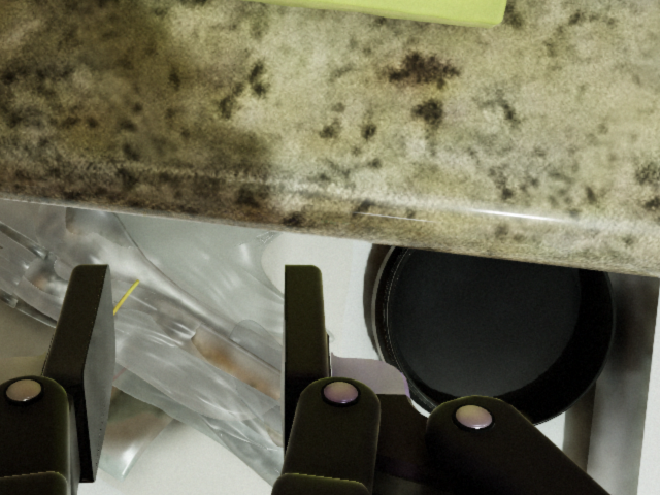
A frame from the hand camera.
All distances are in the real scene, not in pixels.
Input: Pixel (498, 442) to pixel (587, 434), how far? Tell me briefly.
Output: Just about 0.304 m.
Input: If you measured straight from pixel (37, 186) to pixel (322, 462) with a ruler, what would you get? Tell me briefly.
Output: 0.186 m
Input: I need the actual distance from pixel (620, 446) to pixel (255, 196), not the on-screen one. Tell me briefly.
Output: It's about 0.191 m.
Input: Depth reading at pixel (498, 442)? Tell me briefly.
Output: 0.132 m.
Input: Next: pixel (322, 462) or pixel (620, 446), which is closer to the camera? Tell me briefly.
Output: Pixel (322, 462) is nearer.
